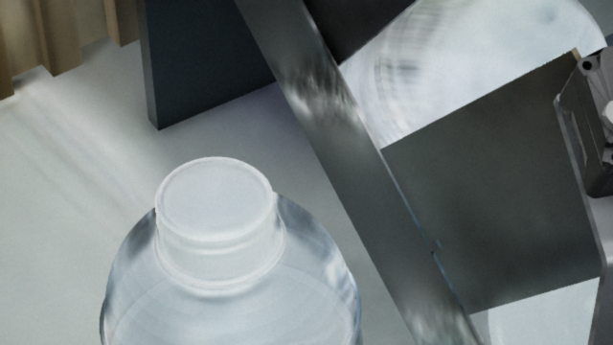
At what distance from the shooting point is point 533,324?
765 millimetres

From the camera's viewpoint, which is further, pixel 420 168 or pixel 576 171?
pixel 420 168

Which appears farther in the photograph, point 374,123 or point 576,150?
point 374,123

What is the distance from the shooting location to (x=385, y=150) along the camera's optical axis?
75.4cm

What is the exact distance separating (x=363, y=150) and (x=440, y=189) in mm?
49

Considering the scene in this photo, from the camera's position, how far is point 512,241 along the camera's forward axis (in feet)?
2.295

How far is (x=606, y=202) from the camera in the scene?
42.5 cm

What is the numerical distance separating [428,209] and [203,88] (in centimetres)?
25.4

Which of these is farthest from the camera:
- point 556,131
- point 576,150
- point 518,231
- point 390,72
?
point 390,72

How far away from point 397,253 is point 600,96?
37.5cm

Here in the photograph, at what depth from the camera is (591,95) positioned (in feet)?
1.350

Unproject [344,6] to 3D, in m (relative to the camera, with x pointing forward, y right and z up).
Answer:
(0.734, 0.014, 0.061)

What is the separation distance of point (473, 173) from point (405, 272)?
92 millimetres

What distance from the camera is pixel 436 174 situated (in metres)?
0.727

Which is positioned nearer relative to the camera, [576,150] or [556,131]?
[576,150]

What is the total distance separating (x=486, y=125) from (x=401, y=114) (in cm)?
6.9

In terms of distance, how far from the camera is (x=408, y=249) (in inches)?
30.40

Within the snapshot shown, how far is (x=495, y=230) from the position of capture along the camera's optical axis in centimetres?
70.7

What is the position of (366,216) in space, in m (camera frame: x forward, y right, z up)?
(0.792, 0.024, -0.017)

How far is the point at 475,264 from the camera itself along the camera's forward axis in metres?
0.732

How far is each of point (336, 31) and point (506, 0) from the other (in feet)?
0.210

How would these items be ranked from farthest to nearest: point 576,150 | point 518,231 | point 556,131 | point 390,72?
point 390,72 > point 518,231 > point 556,131 > point 576,150

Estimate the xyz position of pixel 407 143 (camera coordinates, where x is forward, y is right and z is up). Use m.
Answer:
(0.736, 0.037, 0.011)
